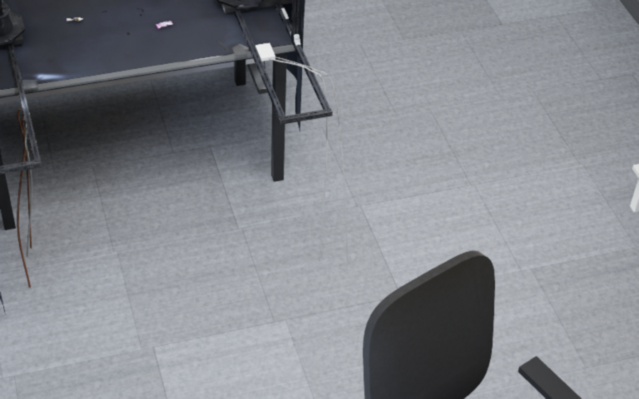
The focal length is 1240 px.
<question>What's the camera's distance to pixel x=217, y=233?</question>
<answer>4.94 meters</answer>
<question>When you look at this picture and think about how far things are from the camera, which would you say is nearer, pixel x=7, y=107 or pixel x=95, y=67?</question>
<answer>pixel x=95, y=67</answer>
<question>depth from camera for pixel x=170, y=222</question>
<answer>4.97 meters</answer>
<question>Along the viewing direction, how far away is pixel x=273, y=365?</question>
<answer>4.49 meters</answer>
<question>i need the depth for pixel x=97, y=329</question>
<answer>4.57 meters</answer>
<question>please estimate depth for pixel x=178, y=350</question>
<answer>4.52 meters</answer>
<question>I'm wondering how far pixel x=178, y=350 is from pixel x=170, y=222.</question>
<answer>0.65 meters</answer>
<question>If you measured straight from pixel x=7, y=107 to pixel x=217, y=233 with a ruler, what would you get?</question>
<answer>1.20 meters</answer>
